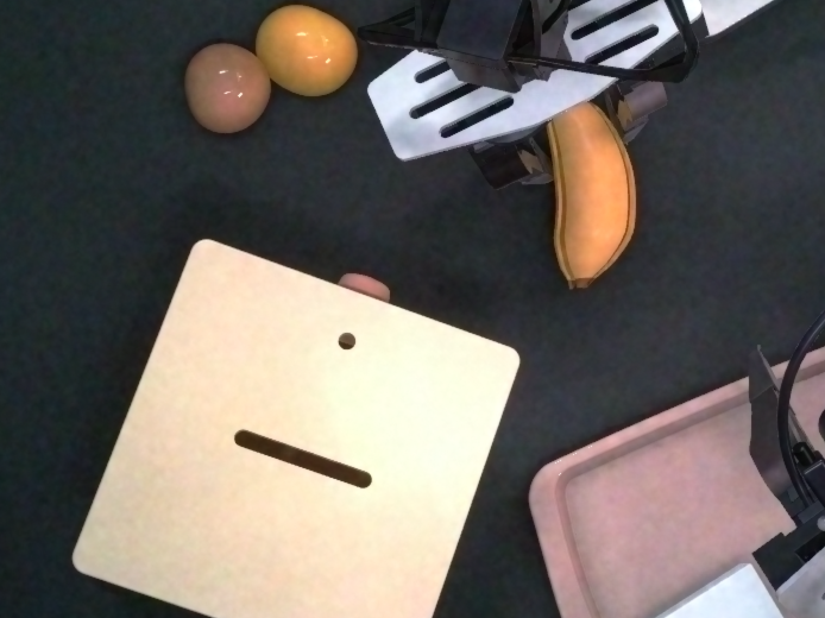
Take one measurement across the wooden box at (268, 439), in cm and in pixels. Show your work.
True span ≈ 14.9 cm
Endpoints: (134, 393), (469, 509)
Span in the image = √((469 − 134)² + (509 − 393)²) = 355 px
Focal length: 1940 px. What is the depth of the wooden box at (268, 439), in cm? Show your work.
Distance from the camera = focal length × true span / span in the image = 1940 × 14.9 / 355 = 81.4 cm
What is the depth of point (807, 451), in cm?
67.4
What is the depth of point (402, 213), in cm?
95.6
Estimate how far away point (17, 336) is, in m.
0.915
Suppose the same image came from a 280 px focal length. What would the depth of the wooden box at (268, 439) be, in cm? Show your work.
Distance from the camera = focal length × true span / span in the image = 280 × 14.9 / 355 = 11.8 cm
